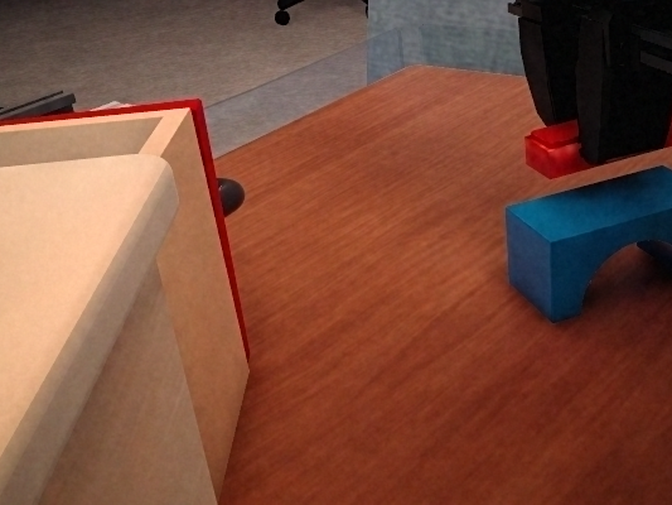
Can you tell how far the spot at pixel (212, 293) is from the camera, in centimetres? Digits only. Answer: 24.5
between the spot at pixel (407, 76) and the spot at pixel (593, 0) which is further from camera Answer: spot at pixel (407, 76)
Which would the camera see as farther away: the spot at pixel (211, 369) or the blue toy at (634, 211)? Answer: blue toy at (634, 211)
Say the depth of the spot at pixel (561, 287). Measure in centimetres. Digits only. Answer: 27.6
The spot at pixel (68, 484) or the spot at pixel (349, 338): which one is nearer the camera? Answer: spot at pixel (68, 484)
